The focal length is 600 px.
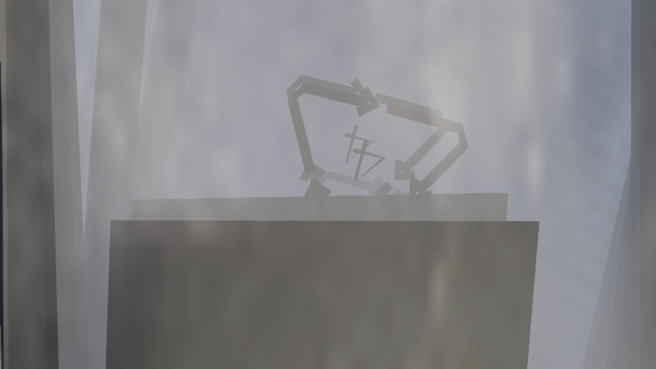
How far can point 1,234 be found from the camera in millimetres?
61

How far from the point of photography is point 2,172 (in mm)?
61

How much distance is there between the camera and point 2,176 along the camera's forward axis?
6.1 centimetres

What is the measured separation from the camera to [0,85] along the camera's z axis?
6.0cm

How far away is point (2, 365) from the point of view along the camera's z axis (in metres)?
0.062

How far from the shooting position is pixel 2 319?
6.1 centimetres

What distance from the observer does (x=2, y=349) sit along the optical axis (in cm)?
6.2

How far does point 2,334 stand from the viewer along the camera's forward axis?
0.061 meters

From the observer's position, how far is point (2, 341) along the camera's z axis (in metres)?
0.061

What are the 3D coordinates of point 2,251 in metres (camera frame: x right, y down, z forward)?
(-0.033, 0.007, 0.061)
